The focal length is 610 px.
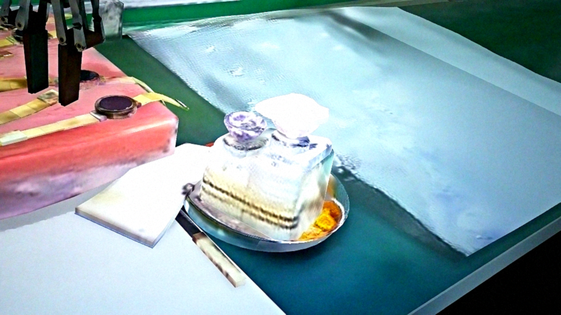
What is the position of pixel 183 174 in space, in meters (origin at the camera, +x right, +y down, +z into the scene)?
(-0.094, 0.017, 0.590)

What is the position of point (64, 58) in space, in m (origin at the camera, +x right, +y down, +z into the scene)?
(-0.194, -0.089, 0.550)

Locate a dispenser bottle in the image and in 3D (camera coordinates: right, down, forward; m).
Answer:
(249, 181), at (-0.028, 0.022, 0.552)

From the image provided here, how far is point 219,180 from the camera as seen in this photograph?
0.572 meters

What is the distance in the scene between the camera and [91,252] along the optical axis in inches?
20.10

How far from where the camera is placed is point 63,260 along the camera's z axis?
1.634 ft

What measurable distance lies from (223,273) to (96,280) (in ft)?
0.335

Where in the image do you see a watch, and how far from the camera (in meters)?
(15, 112), 0.552 meters

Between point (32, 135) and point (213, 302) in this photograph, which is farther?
point (32, 135)

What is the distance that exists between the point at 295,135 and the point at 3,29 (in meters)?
0.401

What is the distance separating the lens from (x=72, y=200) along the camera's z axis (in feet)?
1.860

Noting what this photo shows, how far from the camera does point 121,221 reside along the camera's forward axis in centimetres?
54.3

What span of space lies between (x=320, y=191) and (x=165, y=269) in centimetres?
15.9

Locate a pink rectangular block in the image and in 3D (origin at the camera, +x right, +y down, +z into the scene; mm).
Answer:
[43,141], at (-203, -13, 524)

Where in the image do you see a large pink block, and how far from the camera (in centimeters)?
(112,155), 56.0 centimeters

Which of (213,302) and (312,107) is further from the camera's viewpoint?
(312,107)

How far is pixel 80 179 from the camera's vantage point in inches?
21.46

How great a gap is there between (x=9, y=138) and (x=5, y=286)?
12.5 centimetres

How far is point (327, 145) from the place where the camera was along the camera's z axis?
552 mm

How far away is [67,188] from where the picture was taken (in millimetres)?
539

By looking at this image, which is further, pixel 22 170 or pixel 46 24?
pixel 46 24
